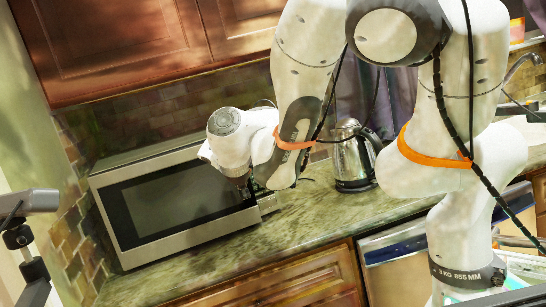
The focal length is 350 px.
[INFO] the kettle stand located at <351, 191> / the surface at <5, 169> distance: 93 cm
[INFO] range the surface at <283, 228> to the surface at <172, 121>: 69 cm
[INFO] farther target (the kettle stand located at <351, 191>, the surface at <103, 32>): the kettle stand located at <351, 191>
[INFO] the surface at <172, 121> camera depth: 144 cm
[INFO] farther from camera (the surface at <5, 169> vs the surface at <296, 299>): the surface at <296, 299>
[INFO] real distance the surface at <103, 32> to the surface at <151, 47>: 13 cm
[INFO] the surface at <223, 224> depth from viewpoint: 106 cm
